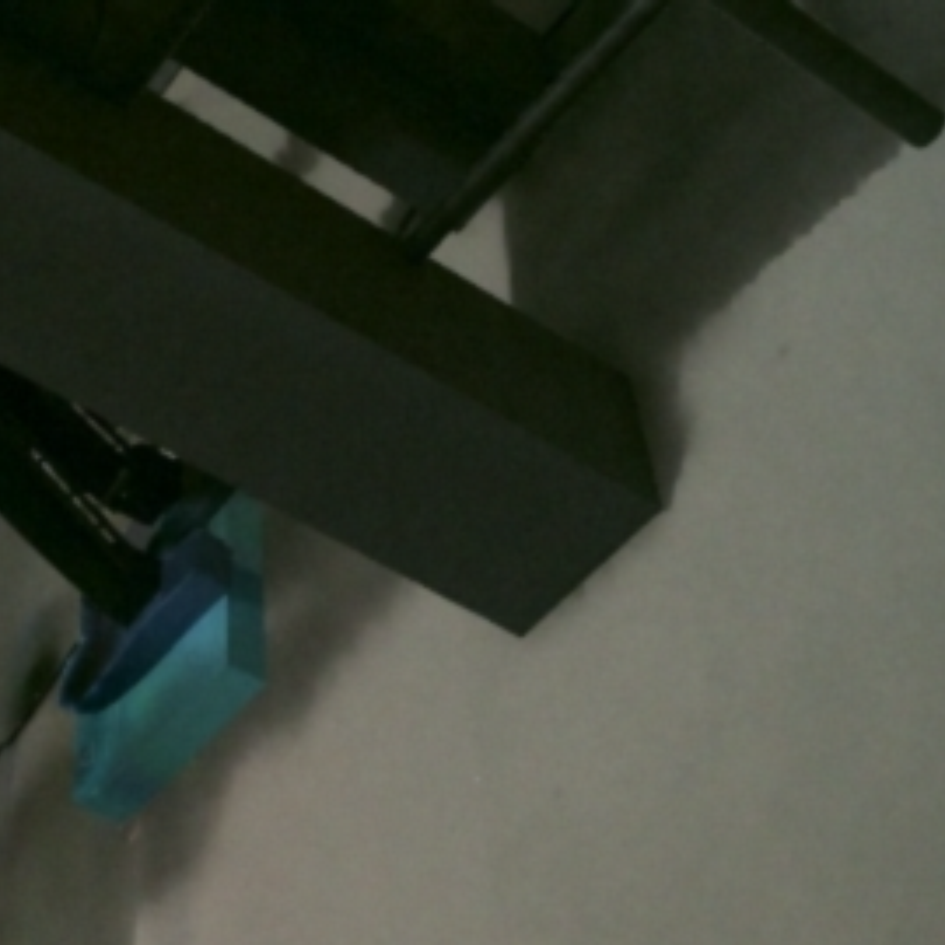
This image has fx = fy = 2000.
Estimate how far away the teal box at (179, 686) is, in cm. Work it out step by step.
Real span ≈ 26.6 cm
Endpoints: (94, 813), (262, 566)
Span in the image = √((262 - 94)² + (813 - 566)²) = 299 px
Distance from the camera = focal length · real span / span in the image = 2000 · 26.6 / 299 = 177.9 cm
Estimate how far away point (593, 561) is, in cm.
130.4
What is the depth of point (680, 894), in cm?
109.7
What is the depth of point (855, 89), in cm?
118.0
